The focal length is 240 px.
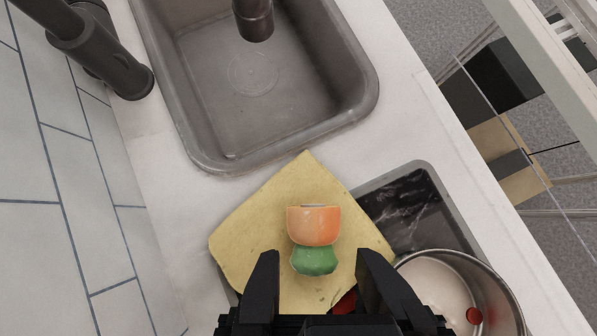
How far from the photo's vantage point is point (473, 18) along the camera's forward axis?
1.001m

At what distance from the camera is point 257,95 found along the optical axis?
0.282m

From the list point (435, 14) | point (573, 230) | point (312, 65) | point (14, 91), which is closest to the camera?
point (14, 91)

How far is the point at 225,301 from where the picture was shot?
18.0 cm

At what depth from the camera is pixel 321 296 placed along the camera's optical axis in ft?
0.570

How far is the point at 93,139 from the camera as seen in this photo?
0.543 ft

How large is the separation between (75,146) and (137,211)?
60mm

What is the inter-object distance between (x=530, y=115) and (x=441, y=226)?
1081 millimetres

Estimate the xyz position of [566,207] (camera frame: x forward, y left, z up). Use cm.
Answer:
(86.2, -93.2, -13.7)

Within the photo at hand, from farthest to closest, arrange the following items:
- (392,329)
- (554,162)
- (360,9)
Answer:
(554,162) → (360,9) → (392,329)

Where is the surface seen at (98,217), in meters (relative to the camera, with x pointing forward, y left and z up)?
(0.139, 0.122, -0.030)

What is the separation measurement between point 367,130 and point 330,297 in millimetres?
139

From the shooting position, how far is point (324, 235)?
0.149 meters

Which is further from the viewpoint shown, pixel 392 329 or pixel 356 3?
pixel 356 3

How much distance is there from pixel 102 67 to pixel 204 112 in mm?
112

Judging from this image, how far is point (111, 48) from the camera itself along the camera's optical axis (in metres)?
0.164

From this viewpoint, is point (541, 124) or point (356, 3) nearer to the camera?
point (356, 3)

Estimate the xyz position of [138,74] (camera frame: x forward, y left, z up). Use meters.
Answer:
(0.194, 0.135, 0.078)

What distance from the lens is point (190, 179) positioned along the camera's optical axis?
19.8cm

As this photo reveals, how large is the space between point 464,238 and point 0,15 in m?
0.345

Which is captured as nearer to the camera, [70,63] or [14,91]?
[14,91]

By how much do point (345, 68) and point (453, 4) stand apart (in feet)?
3.720

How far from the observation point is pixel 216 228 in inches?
7.51
